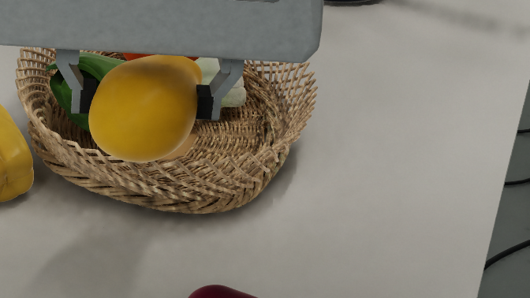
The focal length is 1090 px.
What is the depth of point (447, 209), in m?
0.841
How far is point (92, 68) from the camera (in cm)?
83.8
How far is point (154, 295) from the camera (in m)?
0.707
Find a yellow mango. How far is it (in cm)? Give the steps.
Pixel: (151, 95)
Edge pixels: (93, 97), (195, 115)
Apparent size = √((195 − 93)² + (115 − 97)²) = 104 px
Actual size ≈ 6.2 cm
Distance = focal length × actual size ÷ apparent size = 1090 × 6.2 ÷ 104 = 65.0 cm
